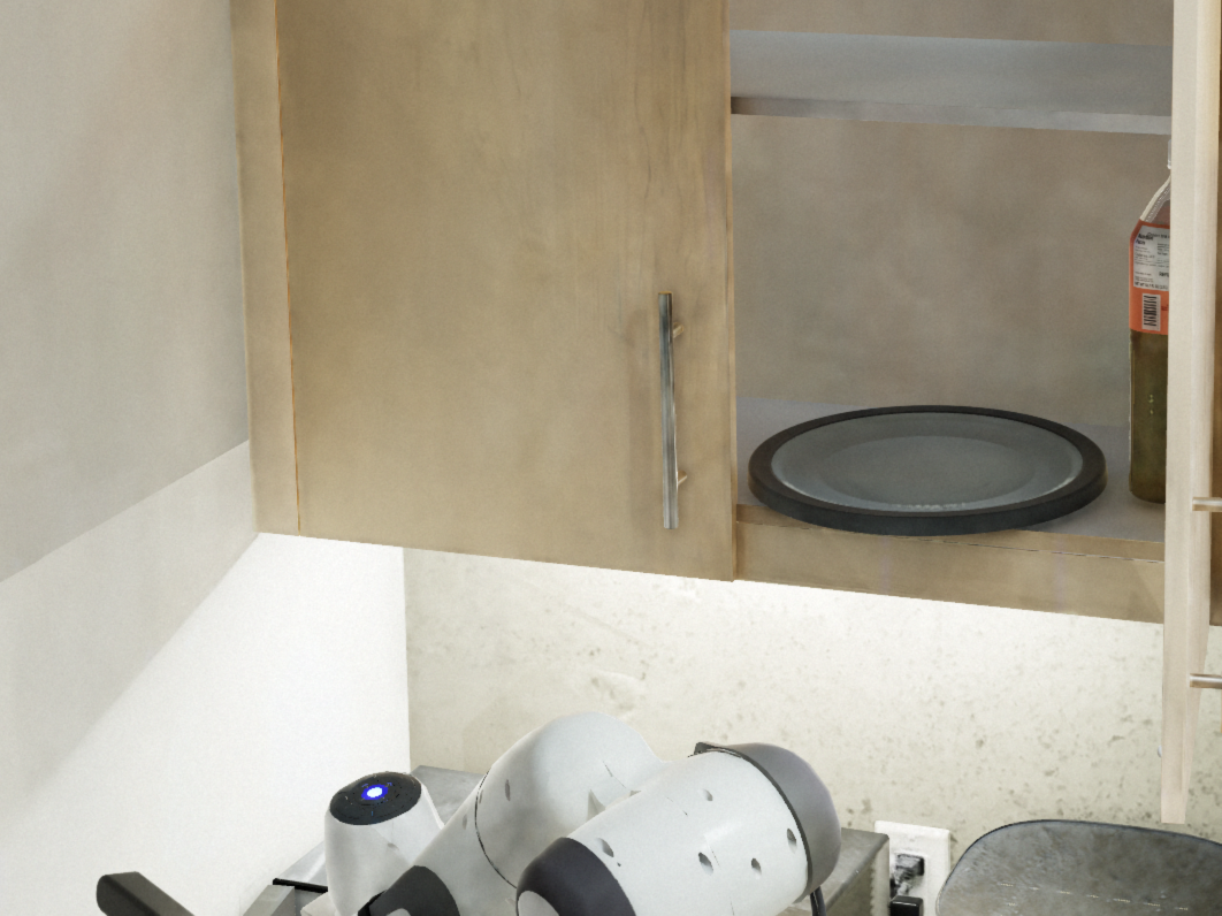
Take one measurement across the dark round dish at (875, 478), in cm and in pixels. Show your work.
Physical size: about 29.9 cm
Opposite edges: (747, 470), (1107, 470)
Size in pixels = 1107 - 747 = 360 px
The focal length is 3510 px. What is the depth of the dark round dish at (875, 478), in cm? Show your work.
Distance = focal length * physical size / size in pixels = 3510 * 29.9 / 360 = 291.5 cm
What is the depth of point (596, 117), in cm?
289.4
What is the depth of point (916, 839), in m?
3.232
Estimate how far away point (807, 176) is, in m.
3.180
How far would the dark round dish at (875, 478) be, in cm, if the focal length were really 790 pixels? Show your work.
Distance = focal length * physical size / size in pixels = 790 * 29.9 / 360 = 65.6 cm
